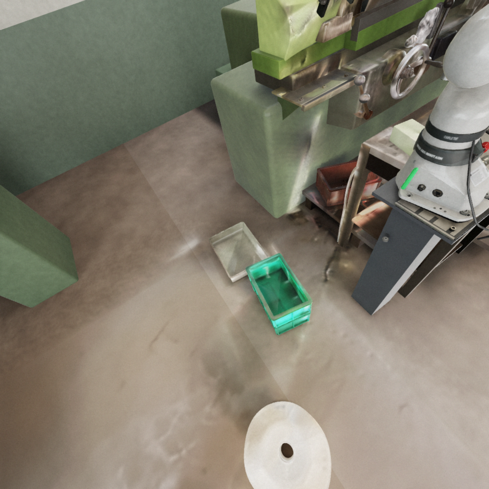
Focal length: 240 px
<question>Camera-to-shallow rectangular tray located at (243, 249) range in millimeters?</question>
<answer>1634 millimeters</answer>
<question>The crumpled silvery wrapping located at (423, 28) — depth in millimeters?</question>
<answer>1055 millimeters</answer>
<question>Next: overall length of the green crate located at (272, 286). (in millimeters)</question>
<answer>326 millimeters</answer>
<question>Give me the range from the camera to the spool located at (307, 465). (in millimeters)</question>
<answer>859 millimeters</answer>
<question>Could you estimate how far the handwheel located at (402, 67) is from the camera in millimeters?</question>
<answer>1016 millimeters</answer>
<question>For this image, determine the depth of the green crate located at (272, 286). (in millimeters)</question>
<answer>1292 millimeters</answer>
